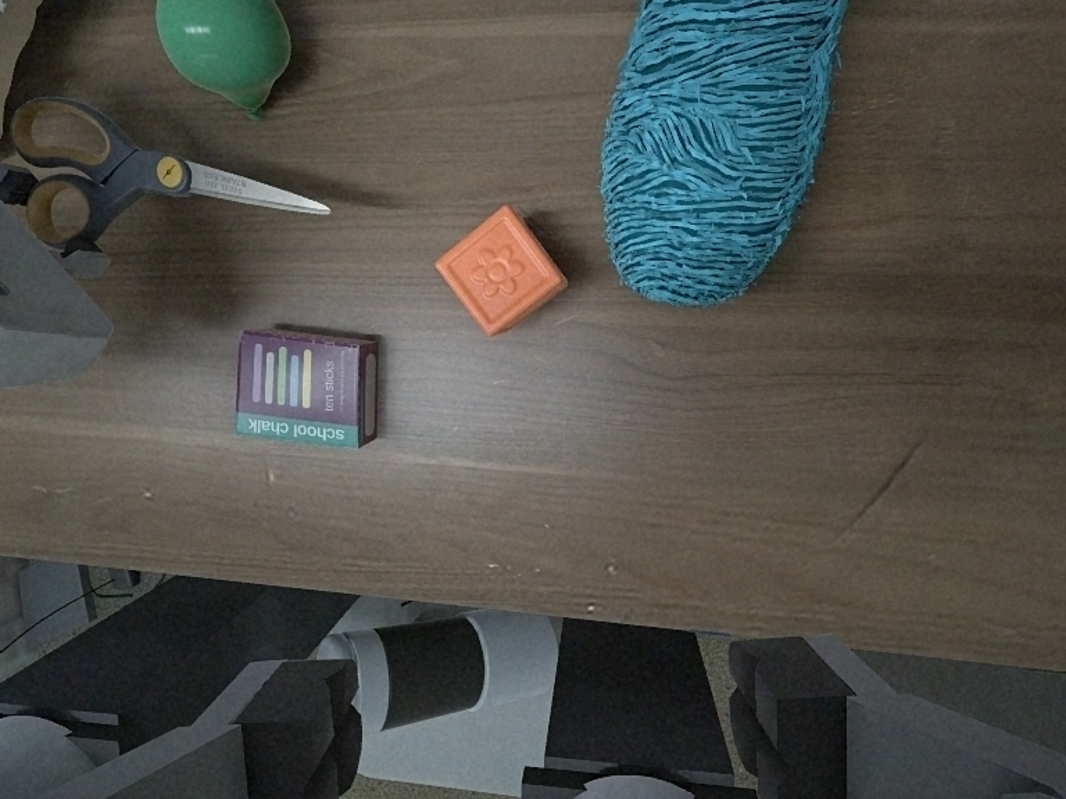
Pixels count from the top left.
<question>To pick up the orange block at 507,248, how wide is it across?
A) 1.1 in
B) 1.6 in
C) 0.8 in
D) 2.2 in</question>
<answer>D) 2.2 in</answer>
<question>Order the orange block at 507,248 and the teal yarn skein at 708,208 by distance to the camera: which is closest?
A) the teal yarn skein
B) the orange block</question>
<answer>A) the teal yarn skein</answer>
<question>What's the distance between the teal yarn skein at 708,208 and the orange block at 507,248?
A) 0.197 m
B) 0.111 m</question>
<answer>B) 0.111 m</answer>
